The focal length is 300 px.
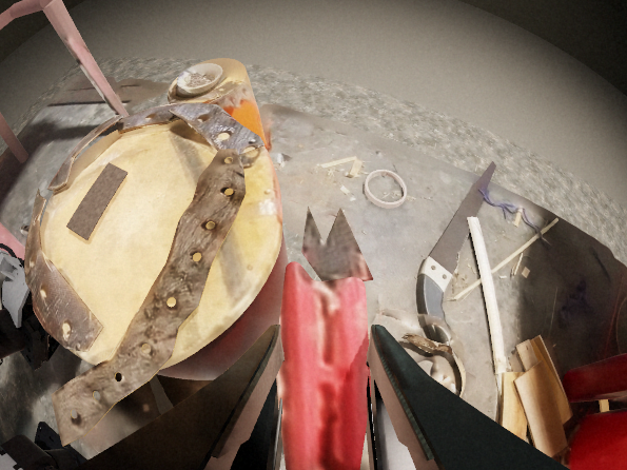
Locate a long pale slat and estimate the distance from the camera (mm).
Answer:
(490, 294), 491 mm

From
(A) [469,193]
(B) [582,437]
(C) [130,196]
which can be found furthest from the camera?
(A) [469,193]

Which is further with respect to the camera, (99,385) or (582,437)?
(582,437)

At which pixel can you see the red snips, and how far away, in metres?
[320, 318], 0.095 metres

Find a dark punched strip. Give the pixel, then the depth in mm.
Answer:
(213, 203), 169 mm

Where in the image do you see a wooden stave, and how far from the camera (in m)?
[536, 379], 0.393 m

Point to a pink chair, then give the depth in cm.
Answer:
(82,54), 40.2 cm

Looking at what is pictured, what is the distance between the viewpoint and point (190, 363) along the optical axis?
6.73 inches

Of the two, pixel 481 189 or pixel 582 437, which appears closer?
pixel 582 437

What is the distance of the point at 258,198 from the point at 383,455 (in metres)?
0.150

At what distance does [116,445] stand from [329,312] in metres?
0.074

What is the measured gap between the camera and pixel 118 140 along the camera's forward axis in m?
0.203

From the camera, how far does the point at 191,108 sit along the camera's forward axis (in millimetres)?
204

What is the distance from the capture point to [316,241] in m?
0.115

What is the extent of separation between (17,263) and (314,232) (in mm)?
360

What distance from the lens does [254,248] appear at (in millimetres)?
163

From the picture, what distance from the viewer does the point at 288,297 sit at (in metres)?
0.100

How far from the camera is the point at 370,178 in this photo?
2.031 feet

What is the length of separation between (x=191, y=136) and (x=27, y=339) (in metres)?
0.313

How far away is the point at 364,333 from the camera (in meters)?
0.092

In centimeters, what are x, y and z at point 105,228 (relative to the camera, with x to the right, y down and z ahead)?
(-13.6, -0.5, 16.5)

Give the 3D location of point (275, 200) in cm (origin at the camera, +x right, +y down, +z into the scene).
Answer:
(-2.3, -2.1, 18.0)
